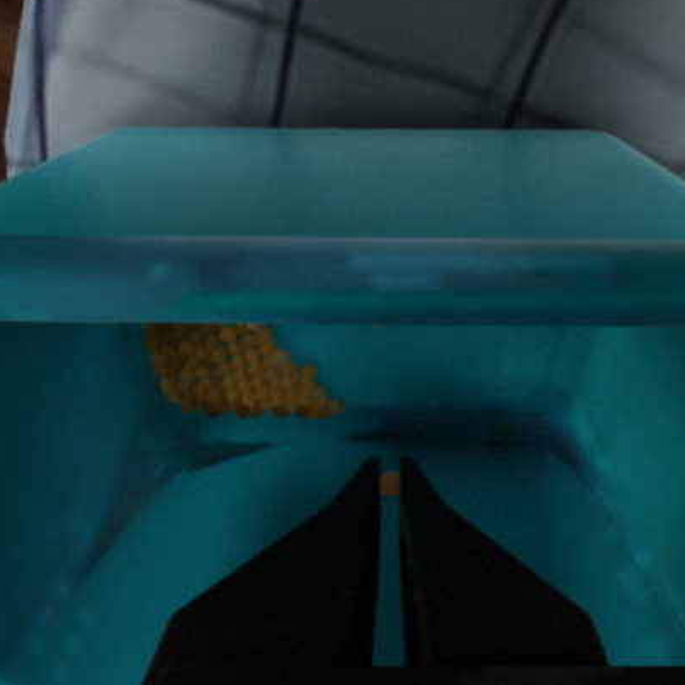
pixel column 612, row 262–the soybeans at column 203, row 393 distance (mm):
176
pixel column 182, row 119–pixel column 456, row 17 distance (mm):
78
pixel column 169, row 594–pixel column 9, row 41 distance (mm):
973
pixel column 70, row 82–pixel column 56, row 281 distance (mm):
114
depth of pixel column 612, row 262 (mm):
70
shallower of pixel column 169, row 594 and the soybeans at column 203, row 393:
pixel column 169, row 594
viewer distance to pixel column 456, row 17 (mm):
143
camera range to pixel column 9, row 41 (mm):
897
